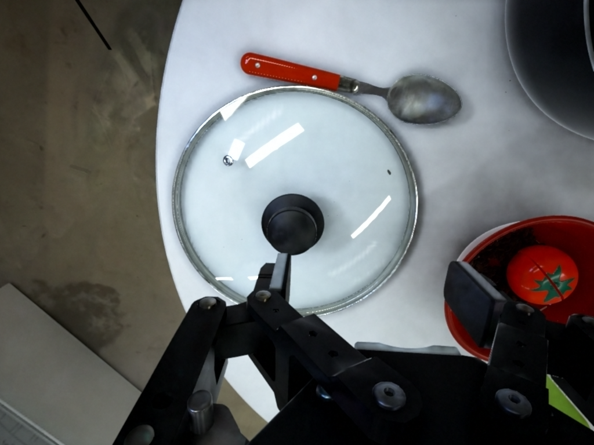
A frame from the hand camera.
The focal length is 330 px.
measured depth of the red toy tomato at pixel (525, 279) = 12 in
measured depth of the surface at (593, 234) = 11 in
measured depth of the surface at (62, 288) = 50 in
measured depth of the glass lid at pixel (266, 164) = 12 in
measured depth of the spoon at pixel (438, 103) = 11 in
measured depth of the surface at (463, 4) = 11 in
